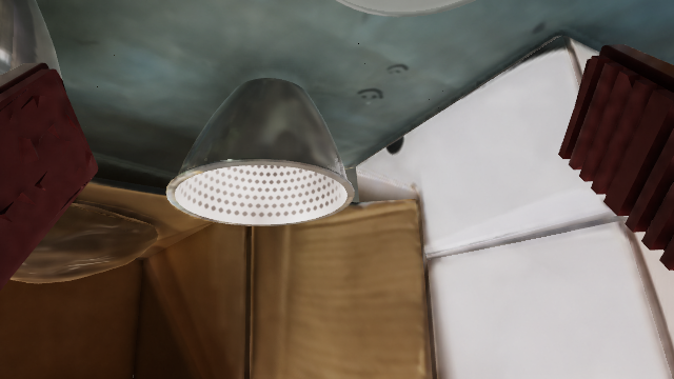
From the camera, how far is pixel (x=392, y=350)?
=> 20 cm
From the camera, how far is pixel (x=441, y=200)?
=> 21 cm
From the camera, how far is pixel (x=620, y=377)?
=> 13 cm
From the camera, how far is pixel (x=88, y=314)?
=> 46 cm
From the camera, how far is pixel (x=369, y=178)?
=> 26 cm
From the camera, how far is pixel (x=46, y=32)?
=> 12 cm
